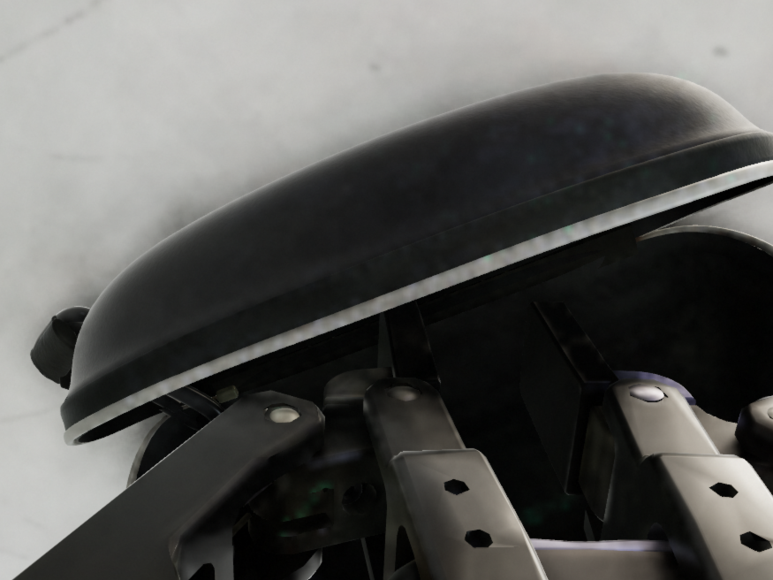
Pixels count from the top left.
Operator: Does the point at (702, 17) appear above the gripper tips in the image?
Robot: Yes.
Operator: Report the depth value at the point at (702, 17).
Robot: Close to 0.179m.
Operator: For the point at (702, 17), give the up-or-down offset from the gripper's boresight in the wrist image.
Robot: Should be 0.062m up.
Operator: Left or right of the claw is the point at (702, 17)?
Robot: Right!
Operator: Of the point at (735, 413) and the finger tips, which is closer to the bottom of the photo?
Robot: The point at (735, 413) is closer to the bottom edge than the finger tips.
